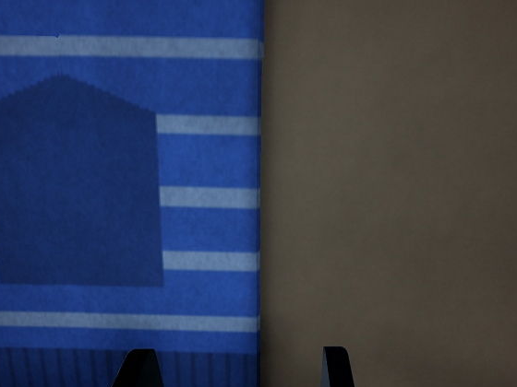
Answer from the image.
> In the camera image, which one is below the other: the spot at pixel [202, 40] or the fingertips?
the fingertips
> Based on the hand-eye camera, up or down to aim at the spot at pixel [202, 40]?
up
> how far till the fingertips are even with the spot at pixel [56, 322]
about 1.2 inches
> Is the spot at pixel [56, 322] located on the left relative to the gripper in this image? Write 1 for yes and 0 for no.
1
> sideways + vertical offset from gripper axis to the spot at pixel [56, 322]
left 3.1 inches / down 0.7 inches
